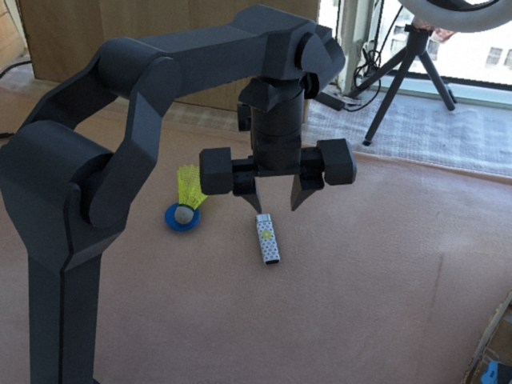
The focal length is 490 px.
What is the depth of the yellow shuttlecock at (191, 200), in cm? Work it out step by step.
Physical span ≈ 8.3 cm
Edges: (190, 221), (193, 165)
Span in pixels = √((193 - 190)² + (221 - 165)²) = 56 px
Depth = focal length · physical span / span in pixels = 490 · 8.3 / 56 = 72.6 cm
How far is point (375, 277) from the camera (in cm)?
67.2
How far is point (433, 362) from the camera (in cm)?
59.0
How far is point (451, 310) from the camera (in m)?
0.634
